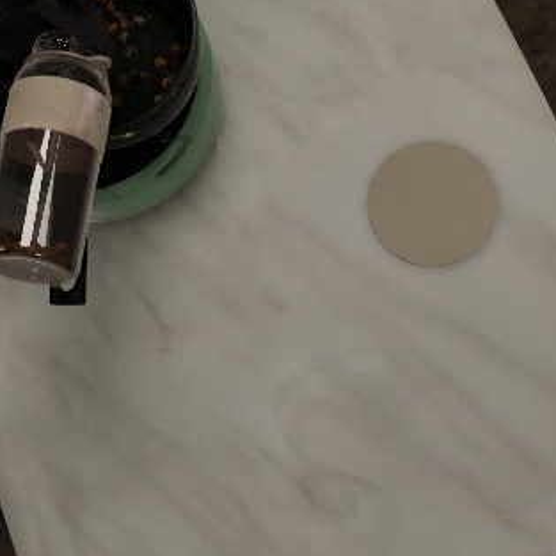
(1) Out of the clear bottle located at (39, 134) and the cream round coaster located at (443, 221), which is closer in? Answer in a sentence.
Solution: Between the clear bottle located at (39, 134) and the cream round coaster located at (443, 221), the lens is nearest to the clear bottle.
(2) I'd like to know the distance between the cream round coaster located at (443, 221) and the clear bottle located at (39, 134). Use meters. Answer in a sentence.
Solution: The estimated distance from the clear bottle located at (39, 134) to the cream round coaster located at (443, 221) is 0.414 m.
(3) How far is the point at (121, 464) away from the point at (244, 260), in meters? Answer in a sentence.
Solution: A straight line from the point at (121, 464) to the point at (244, 260) would be 0.231 m long.
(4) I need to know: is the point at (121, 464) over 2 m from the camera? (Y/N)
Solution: N.
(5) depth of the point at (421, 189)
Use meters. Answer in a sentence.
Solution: From the viewpoint of this photo, the point at (421, 189) is 1.014 m away.
